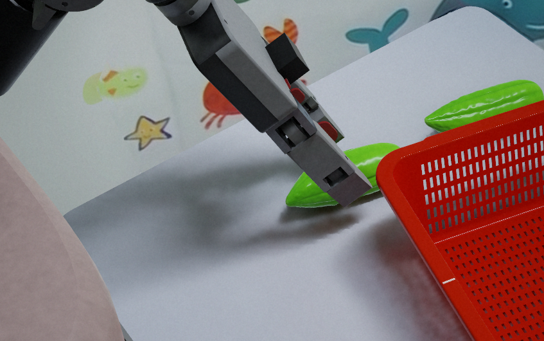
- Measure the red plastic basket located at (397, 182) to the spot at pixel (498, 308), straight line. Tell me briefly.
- approx 15.1 centimeters
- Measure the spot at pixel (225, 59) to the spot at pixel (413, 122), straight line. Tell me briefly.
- approx 37.5 centimeters
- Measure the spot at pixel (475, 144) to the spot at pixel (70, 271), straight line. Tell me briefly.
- approx 74.6 centimeters
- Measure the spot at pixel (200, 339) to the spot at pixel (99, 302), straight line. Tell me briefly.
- approx 69.0 centimeters
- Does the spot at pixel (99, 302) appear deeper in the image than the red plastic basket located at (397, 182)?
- No
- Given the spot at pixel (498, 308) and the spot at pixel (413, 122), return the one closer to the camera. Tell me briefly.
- The spot at pixel (498, 308) is closest.
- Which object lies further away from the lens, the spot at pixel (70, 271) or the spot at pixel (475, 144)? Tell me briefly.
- The spot at pixel (475, 144), it's more distant.
